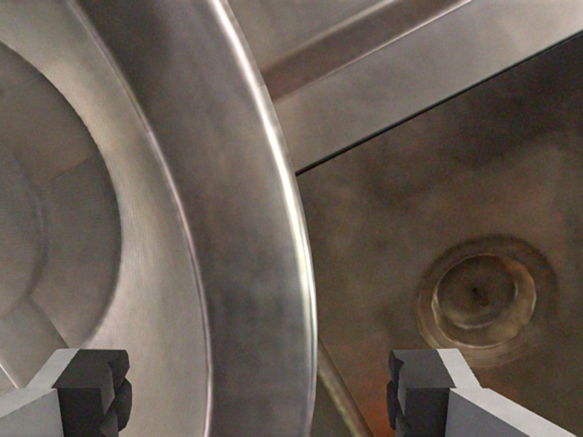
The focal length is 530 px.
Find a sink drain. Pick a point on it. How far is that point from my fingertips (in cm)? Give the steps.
Where the fingertips would meet: at (259, 372), depth ≈ 12.2 cm
Sink drain: at (493, 300), depth ≈ 45.6 cm
Forward = object depth - fingertip depth = 45.6 - 12.2 = 33.4 cm
Right of the fingertips ≈ 18.3 cm
Down from the fingertips ≈ 3.5 cm
Distance = √(forward² + right² + down²) = √(33.4² + 18.3² + 3.5²) = 38.2 cm
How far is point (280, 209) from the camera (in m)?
0.101
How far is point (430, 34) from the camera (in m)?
0.196
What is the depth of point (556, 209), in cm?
40.3
